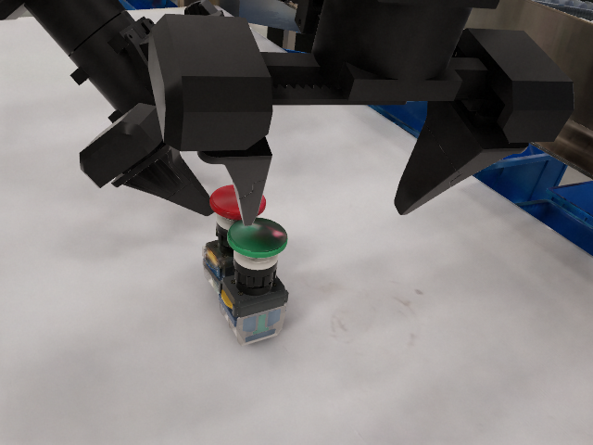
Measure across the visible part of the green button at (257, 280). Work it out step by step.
Real span ≈ 4.2 cm
Opposite edges: (218, 281), (280, 280)
Apparent span = √((280 − 218)² + (281 − 280)²) = 62 px
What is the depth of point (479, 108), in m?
0.29
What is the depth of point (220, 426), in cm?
36.4
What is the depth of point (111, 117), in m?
0.48
